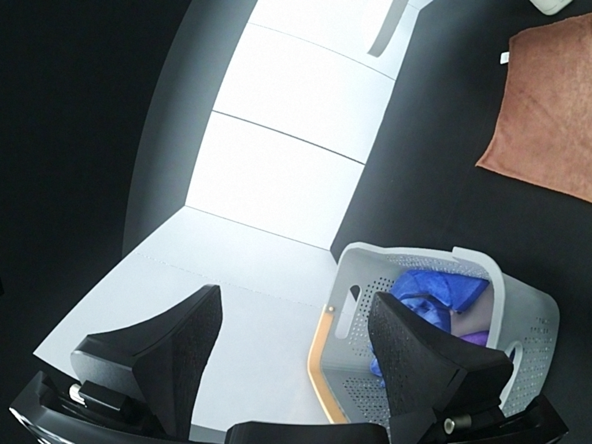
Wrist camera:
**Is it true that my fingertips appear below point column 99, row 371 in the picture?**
No.

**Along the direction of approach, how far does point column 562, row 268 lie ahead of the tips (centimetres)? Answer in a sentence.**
Along the gripper's pointing direction, point column 562, row 268 lies ahead of the fingertips by 9.8 centimetres.

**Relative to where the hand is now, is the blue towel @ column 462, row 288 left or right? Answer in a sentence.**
Horizontally, the blue towel @ column 462, row 288 is offset from the gripper to the right.

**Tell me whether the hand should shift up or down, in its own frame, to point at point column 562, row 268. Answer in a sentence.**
To aim directly at point column 562, row 268, the end effector must shift, in its own frame, down.

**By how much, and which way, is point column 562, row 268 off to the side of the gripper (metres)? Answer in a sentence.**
Measured left/right from the fingertips, point column 562, row 268 sits 0.347 metres right.

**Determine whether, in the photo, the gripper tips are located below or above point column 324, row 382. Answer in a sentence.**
The gripper tips appear above point column 324, row 382 in the photo.

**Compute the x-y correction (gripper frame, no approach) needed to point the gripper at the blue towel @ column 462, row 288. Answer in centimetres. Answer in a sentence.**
To center the blue towel @ column 462, row 288 on the tool axis, the gripper moves 25.2 centimetres right and 12.7 centimetres down.

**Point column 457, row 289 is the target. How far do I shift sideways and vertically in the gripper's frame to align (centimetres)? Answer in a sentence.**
The alignment correction needed for point column 457, row 289 in gripper coordinates is 24.5 centimetres right and 13.2 centimetres down.

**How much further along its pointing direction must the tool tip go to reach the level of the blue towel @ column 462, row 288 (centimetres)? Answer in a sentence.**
The approach-axis offset between the TCP and the blue towel @ column 462, row 288 is 20.2 centimetres.

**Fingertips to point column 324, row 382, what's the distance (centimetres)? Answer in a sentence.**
The gap from the gripper tips to point column 324, row 382 is around 38.8 centimetres.

